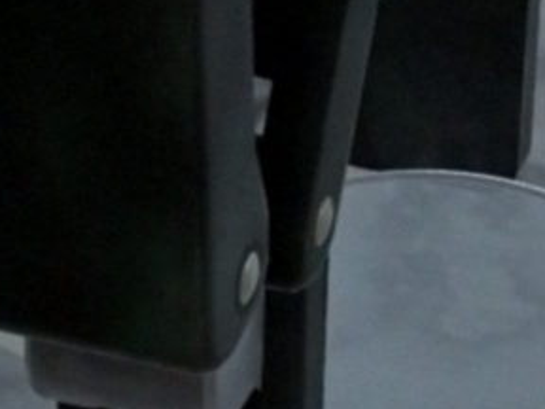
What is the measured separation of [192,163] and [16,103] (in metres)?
0.01

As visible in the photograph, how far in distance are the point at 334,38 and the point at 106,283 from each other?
0.03 meters

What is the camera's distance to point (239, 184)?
0.703 feet

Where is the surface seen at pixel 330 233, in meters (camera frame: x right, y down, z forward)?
(0.005, 0.002, 0.242)

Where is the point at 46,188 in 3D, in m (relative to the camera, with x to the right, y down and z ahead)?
(-0.016, -0.001, 0.211)

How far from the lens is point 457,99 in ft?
1.04

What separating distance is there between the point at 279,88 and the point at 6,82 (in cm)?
3.3

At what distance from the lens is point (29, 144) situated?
0.685 feet

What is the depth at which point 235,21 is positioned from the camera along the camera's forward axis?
20.6 centimetres

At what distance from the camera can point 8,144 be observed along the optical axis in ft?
0.69

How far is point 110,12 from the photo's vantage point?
199 mm

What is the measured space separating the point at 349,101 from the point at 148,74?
40mm

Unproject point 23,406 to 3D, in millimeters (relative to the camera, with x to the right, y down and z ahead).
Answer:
(-30, 24, 363)

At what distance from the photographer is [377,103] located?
32.1 centimetres

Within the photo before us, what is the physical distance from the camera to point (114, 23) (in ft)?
0.66

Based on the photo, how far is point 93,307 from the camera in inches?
8.51
